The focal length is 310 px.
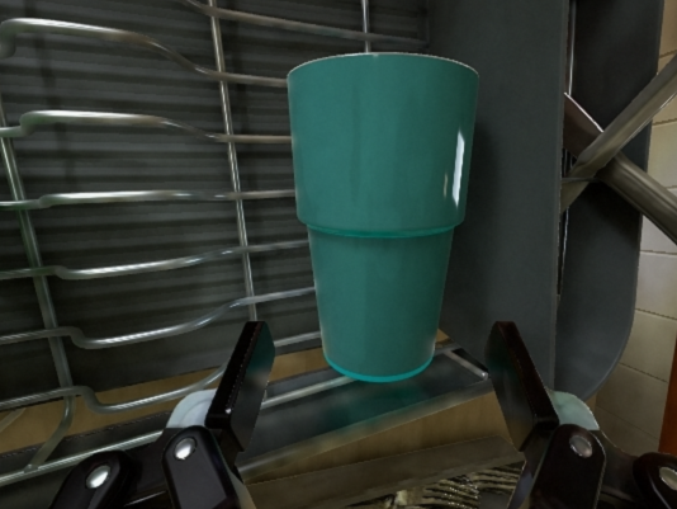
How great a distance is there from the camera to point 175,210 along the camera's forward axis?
0.193m

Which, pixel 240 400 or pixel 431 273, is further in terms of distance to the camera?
pixel 431 273

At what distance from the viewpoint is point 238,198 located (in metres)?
0.178

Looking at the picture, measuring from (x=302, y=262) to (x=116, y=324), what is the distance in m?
0.111

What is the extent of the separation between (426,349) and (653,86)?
0.454 feet

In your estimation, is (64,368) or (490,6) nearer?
(490,6)

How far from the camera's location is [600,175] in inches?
4.93

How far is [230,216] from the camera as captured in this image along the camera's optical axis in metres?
0.198

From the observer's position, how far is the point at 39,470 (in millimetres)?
139

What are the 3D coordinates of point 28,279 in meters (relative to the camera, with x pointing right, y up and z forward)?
(-0.158, -0.013, 0.181)

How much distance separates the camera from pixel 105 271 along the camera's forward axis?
0.450 ft

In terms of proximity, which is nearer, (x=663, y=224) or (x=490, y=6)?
(x=663, y=224)

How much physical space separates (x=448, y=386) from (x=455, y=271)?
6.8 centimetres

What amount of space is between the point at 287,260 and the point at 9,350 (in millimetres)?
148

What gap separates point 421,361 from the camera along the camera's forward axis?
15.2cm

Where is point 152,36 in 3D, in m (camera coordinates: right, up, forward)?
(-0.096, 0.117, 0.179)

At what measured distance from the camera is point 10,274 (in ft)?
0.512
